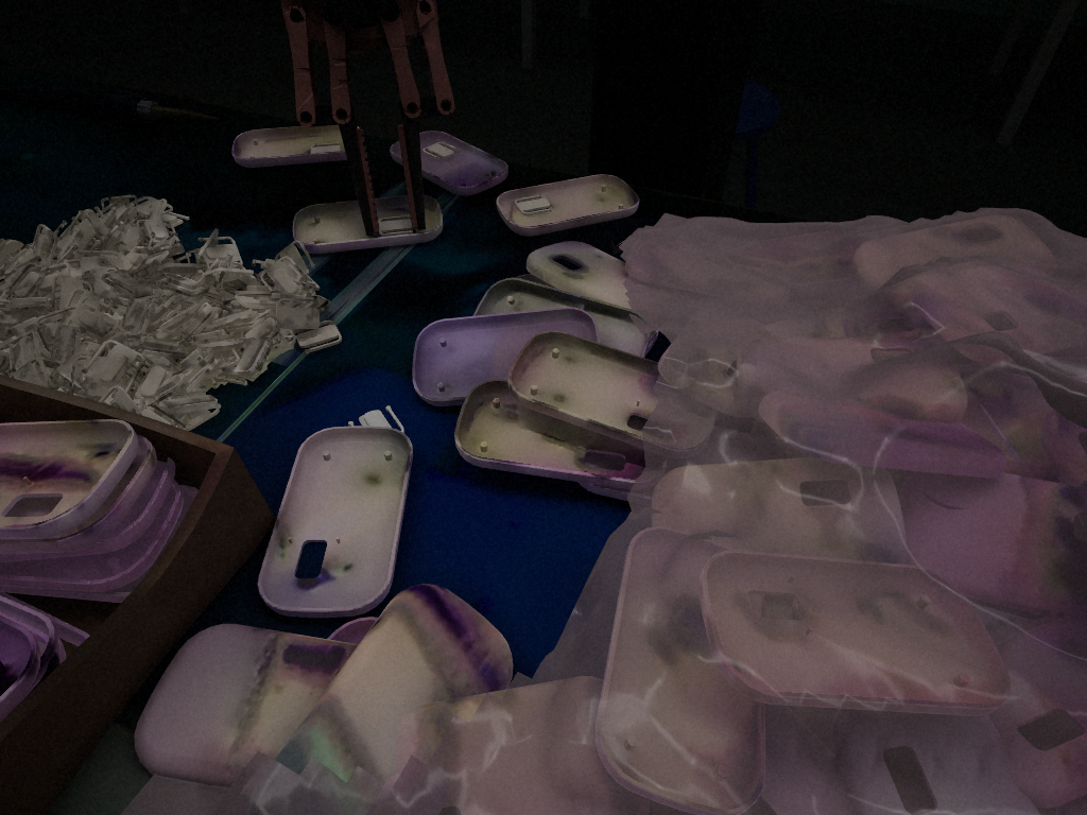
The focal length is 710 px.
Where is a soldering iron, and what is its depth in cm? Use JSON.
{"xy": [137, 113], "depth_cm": 52.3}
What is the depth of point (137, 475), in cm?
22.8
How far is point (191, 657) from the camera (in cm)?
22.4
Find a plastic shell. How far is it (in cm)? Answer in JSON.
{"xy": [33, 464], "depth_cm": 23.5}
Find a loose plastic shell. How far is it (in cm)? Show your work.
Pixel: (366, 485)
Edge pixels: (279, 512), (399, 531)
Size in pixels = sqrt((399 - 279)**2 + (531 - 512)**2) = 121 px
Physical size ~ 4.9 cm
Depth = focal length * physical size / size in pixels = 710 * 4.9 / 121 = 28.8 cm
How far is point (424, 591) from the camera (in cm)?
22.8
